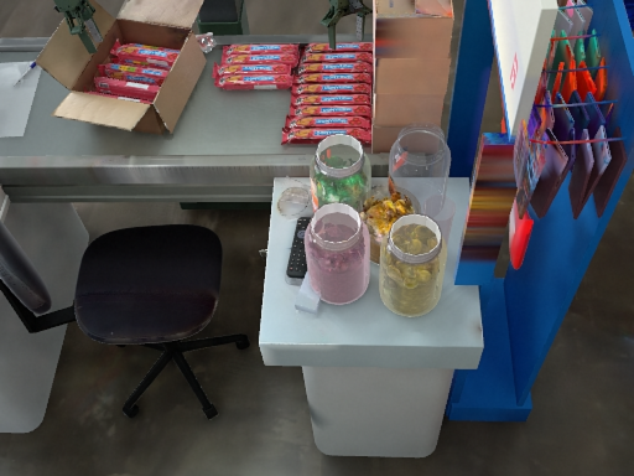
Distance of pixel (504,253) from the lens (meters)? Round it. Answer in JSON. -> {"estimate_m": 2.9}
Find the distance between pixel (386,163) and the camera. Measure in meters. Round it. Answer in JSON. -> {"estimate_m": 2.0}
What is the Euclidean distance between pixel (112,25) and pixel (386,163) (meters)? Round it. Answer in JSON. -> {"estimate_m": 0.9}
